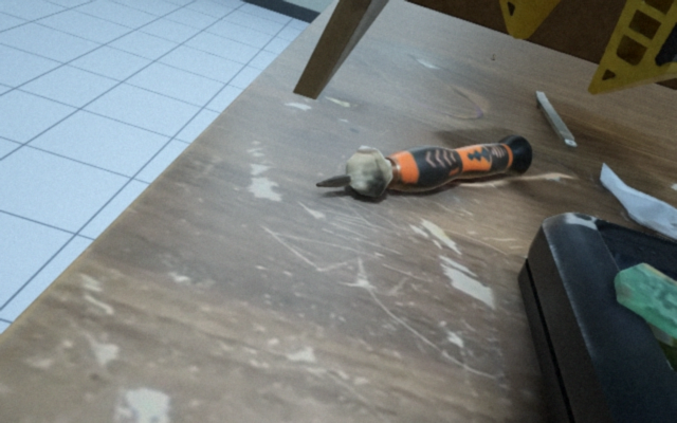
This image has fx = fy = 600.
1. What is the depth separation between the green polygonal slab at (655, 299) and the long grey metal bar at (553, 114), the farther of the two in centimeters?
25.9
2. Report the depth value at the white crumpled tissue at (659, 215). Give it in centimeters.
30.3
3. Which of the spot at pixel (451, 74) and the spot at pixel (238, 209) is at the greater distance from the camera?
spot at pixel (451, 74)
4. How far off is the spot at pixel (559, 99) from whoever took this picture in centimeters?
47.6
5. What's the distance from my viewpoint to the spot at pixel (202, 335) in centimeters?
14.9
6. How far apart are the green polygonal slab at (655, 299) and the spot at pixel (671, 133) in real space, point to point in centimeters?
38.7
